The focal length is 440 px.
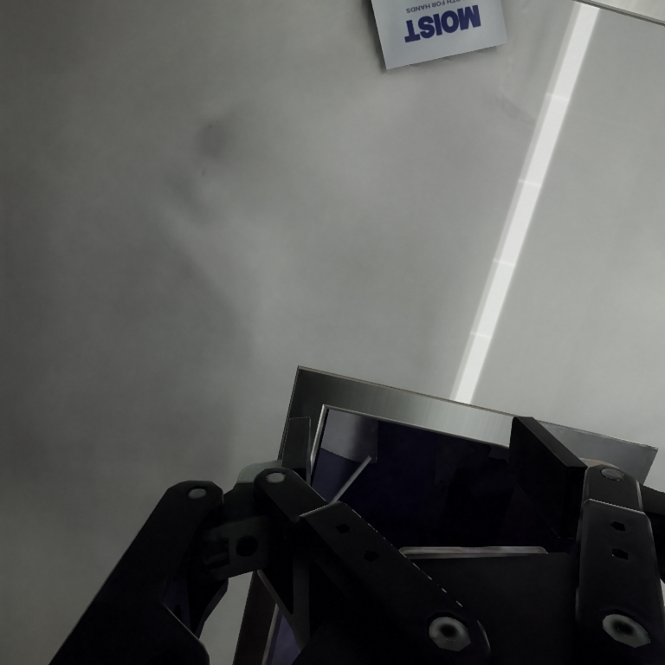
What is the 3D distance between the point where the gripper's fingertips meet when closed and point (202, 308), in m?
0.113

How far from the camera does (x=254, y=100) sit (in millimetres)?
193

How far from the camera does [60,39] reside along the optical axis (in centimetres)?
18.8

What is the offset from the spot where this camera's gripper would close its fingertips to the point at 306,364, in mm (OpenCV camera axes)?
(-41, -22, 53)

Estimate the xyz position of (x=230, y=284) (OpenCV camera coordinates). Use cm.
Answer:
(-4.8, -2.3, 21.1)

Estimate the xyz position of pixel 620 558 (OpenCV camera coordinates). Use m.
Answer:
(0.051, 0.040, 0.079)

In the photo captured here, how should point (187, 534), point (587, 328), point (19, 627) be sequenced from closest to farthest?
point (187, 534) < point (587, 328) < point (19, 627)

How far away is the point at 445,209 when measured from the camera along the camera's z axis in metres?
0.202

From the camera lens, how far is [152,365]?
22.0 centimetres

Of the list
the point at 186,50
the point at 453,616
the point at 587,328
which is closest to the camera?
the point at 453,616

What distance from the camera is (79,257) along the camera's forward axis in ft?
0.685

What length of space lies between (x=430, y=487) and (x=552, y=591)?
596 millimetres

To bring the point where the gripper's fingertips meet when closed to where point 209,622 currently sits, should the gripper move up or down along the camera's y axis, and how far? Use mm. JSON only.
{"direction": "down", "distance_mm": 127}

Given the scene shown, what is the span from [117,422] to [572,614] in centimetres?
21.4

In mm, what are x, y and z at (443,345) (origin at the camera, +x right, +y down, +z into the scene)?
(54, 6, 216)

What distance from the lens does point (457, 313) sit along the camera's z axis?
21.3 centimetres

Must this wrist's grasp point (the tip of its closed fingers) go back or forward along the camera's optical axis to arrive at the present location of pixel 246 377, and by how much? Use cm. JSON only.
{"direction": "forward", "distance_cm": 5.4}

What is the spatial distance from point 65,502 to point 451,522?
21.94 inches

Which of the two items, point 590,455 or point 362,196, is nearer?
point 362,196

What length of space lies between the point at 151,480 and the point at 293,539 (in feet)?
0.559

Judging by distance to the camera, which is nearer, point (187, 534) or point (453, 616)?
point (453, 616)

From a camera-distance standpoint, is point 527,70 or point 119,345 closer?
point 527,70

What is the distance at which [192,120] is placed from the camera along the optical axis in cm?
19.5

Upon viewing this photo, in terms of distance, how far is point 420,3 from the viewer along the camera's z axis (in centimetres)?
17.8

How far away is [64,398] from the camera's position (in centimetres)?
22.4

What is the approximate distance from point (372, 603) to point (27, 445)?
231 millimetres

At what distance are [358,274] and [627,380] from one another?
5.66 inches
